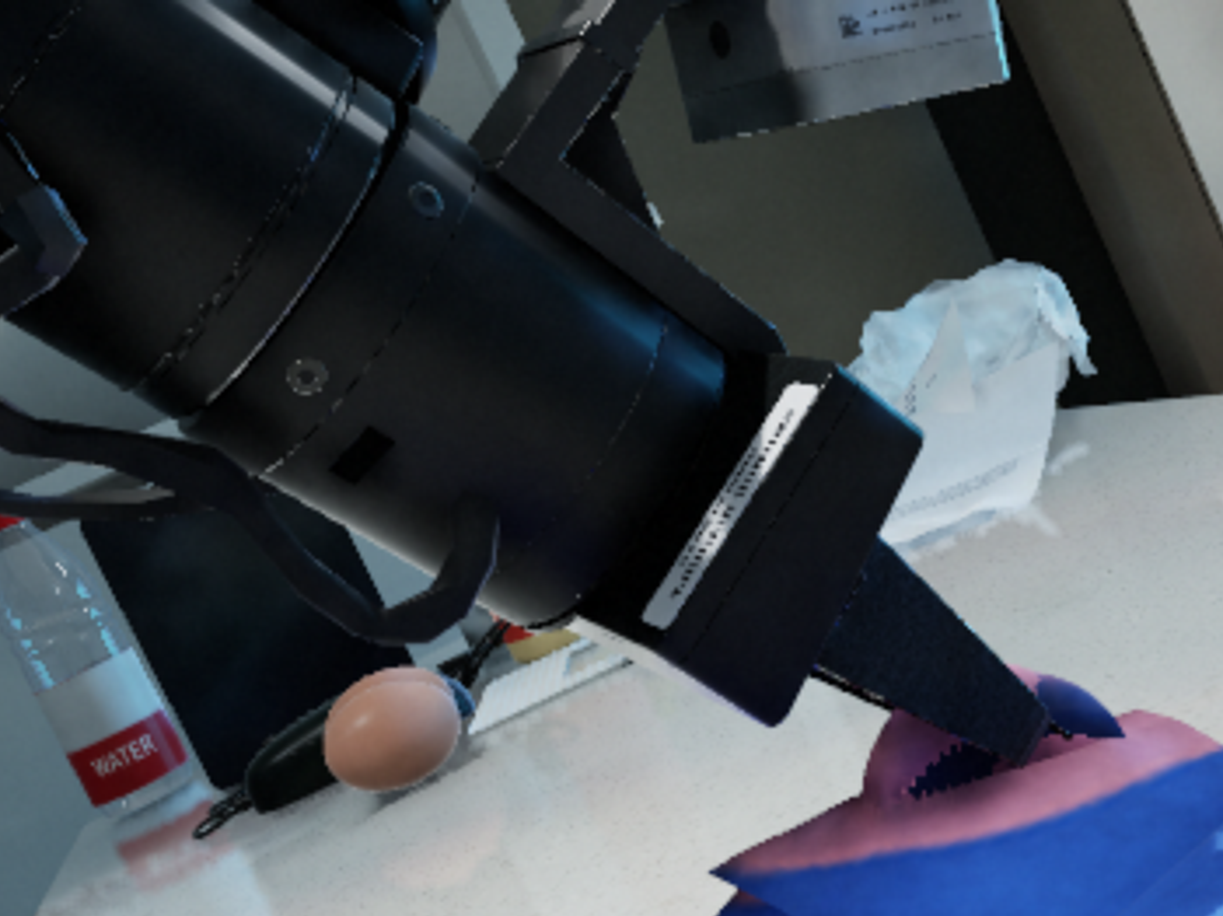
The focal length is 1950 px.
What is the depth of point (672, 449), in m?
0.293
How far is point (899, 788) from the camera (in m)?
0.345
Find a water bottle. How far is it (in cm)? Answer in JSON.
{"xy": [64, 655], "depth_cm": 115.7}
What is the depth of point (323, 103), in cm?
26.9
